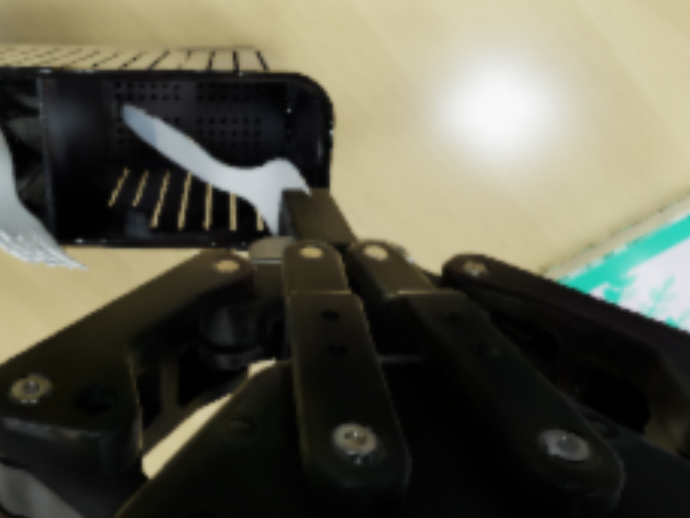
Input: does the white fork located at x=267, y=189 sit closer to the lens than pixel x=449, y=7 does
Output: yes
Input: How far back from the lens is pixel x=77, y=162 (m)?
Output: 0.221
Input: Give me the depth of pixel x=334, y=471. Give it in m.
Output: 0.072
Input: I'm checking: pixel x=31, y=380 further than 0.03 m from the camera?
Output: yes
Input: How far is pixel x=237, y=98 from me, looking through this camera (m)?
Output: 0.290
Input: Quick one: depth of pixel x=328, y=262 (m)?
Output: 0.124
